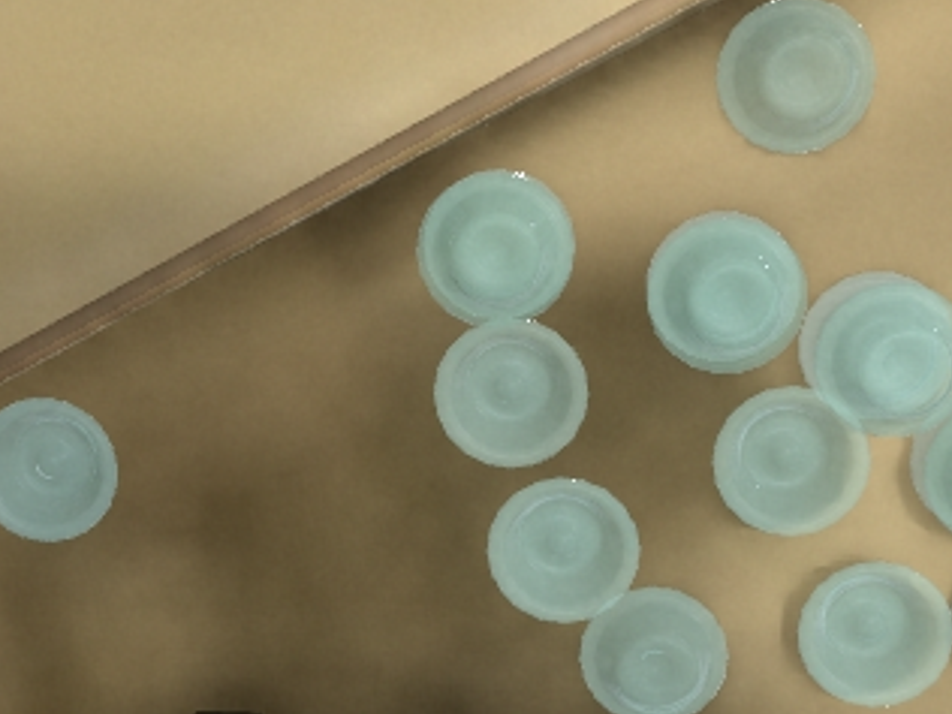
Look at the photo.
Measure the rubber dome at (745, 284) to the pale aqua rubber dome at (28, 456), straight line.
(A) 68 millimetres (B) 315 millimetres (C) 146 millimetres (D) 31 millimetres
A
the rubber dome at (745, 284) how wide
13 millimetres
